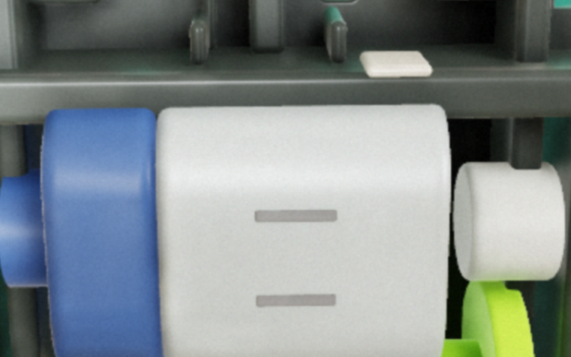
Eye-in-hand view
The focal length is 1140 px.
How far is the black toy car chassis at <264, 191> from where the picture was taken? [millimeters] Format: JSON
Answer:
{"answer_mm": 73}
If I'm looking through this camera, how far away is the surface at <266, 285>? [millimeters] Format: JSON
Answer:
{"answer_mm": 75}
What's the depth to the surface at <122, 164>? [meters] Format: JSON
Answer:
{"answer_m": 0.073}
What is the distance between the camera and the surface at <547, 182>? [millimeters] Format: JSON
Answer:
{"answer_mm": 79}
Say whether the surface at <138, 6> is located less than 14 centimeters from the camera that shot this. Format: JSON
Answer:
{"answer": true}
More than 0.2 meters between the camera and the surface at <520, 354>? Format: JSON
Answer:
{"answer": false}
